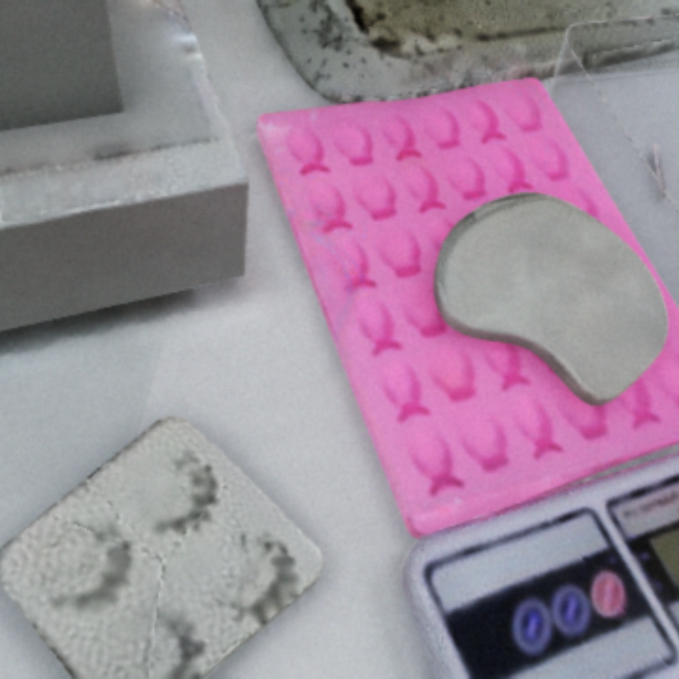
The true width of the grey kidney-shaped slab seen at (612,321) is 9.5 cm.
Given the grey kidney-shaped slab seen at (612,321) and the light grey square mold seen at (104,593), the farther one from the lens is the grey kidney-shaped slab.
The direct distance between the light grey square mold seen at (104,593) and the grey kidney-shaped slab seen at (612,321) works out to 20.9 cm.
